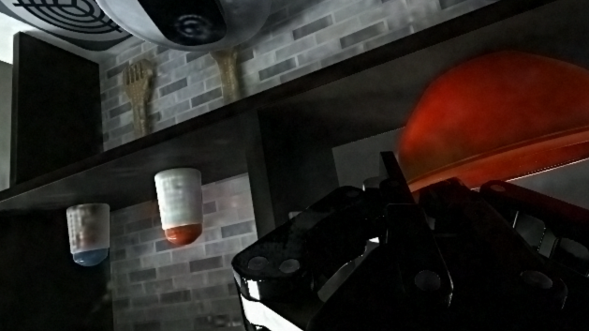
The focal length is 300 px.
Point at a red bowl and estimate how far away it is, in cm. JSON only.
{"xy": [476, 107], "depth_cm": 11.6}
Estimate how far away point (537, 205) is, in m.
0.10
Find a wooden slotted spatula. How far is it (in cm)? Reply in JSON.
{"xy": [138, 88], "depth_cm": 36.7}
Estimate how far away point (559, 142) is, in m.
0.10
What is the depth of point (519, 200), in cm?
10.7
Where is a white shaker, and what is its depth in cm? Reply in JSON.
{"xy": [175, 203], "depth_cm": 23.4}
